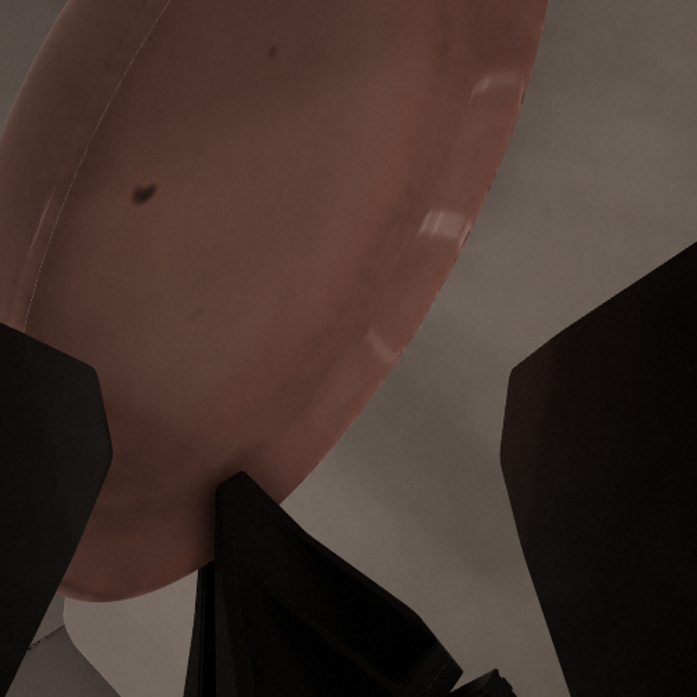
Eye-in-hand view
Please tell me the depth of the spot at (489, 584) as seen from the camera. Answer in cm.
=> Its depth is about 39.5 centimetres.
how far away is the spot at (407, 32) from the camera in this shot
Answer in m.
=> I'd estimate 0.211 metres.
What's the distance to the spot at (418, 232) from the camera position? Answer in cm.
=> 27.8 centimetres.
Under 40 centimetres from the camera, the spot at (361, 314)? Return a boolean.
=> true
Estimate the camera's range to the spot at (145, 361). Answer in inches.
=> Maybe 7.3 inches.
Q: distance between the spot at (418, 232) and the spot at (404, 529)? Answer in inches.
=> It's about 7.8 inches.
